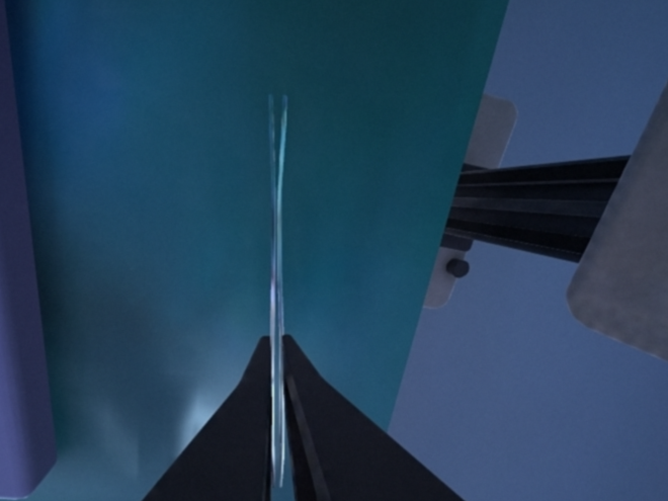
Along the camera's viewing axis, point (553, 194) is 407mm out.
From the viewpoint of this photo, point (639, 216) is 188mm away.
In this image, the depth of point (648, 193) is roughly 188mm.
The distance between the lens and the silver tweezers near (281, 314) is 103mm.
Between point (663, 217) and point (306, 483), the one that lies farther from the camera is point (663, 217).
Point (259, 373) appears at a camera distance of 76mm.
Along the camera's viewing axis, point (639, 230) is 186mm out.
